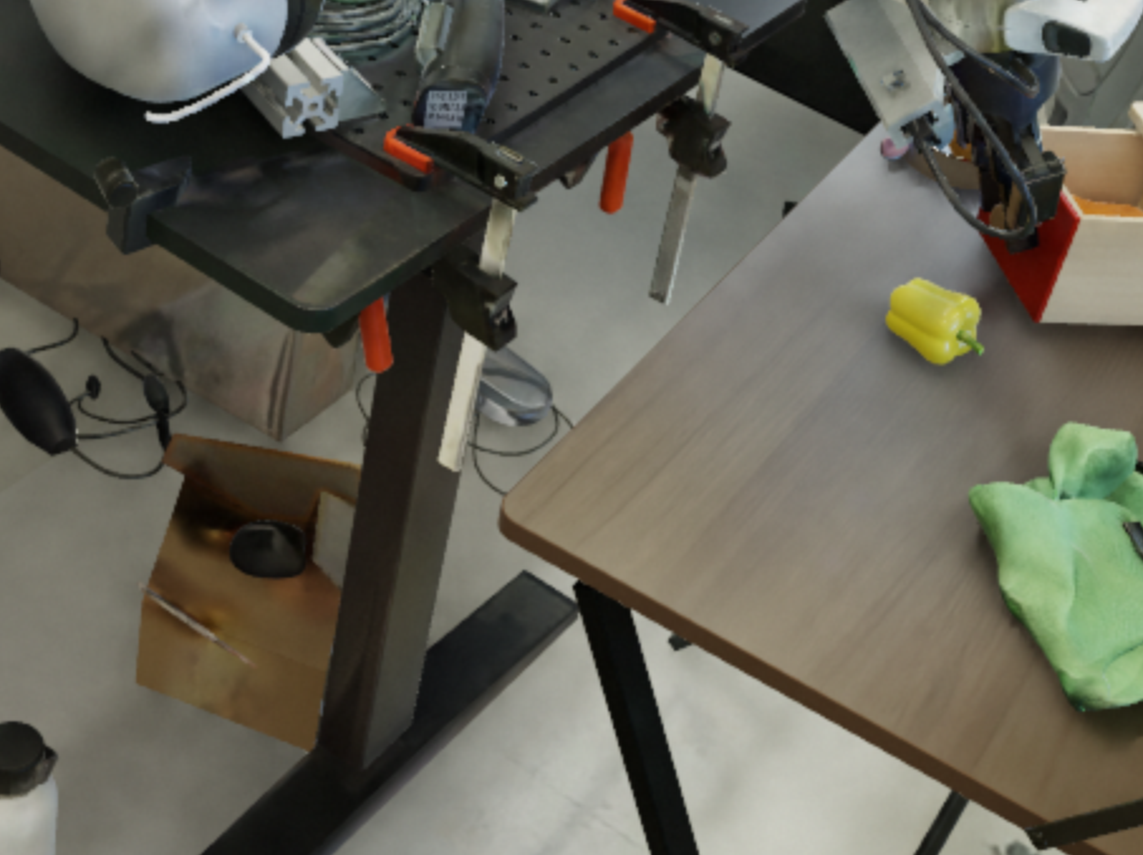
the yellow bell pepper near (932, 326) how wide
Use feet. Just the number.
0.2

